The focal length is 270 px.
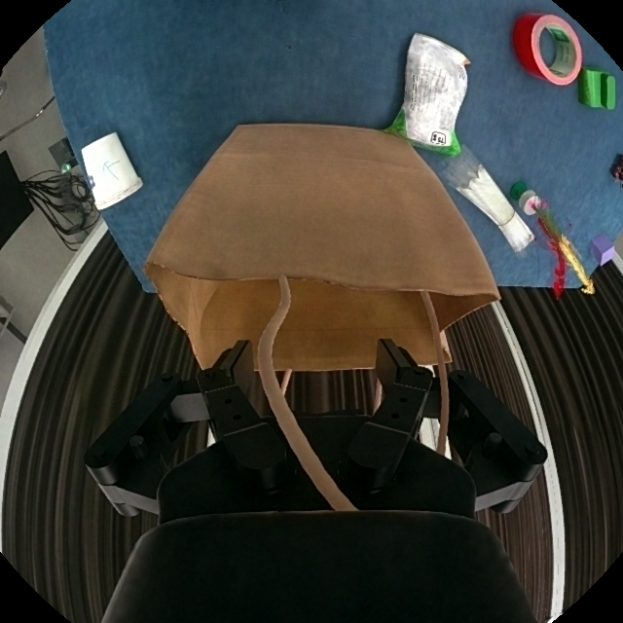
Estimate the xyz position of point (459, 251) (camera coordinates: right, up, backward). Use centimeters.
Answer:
(9.5, 3.8, -15.2)

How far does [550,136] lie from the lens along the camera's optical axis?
241mm

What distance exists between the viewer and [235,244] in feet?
0.43

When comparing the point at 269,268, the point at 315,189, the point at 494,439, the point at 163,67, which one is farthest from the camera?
the point at 163,67

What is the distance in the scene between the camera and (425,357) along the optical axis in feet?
0.68

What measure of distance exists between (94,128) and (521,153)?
2.044 feet

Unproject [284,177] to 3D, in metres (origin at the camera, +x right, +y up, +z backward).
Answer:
(-0.019, 0.094, -0.174)

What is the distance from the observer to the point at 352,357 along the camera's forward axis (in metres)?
0.20

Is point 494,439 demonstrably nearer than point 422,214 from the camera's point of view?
Yes

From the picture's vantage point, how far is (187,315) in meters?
0.16

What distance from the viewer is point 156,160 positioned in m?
0.29

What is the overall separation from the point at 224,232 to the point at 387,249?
90 mm

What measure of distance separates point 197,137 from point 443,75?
0.30 m

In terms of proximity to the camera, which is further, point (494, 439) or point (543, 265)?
point (543, 265)

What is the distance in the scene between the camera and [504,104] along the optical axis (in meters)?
0.22

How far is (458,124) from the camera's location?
0.26 metres

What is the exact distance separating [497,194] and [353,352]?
0.34m
